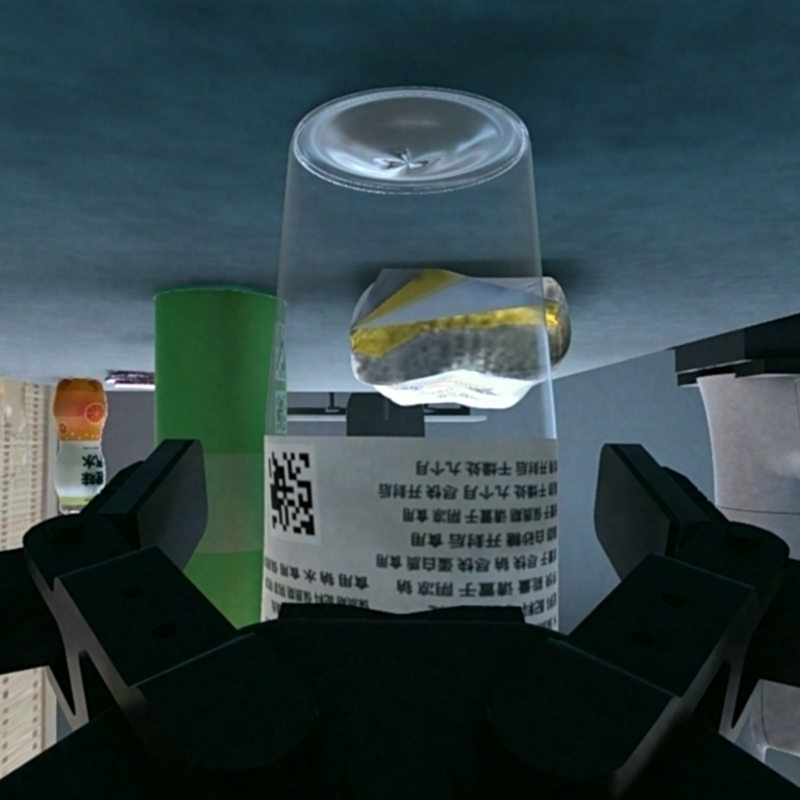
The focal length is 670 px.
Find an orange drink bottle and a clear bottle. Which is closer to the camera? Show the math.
Orange drink bottle: pixel (89, 405), depth ≈ 87.9 cm
Clear bottle: pixel (438, 288), depth ≈ 12.5 cm
Comparison: 12.5 < 87.9
Answer: clear bottle
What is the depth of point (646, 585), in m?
0.079
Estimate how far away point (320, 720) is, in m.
0.067
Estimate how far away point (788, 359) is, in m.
0.635
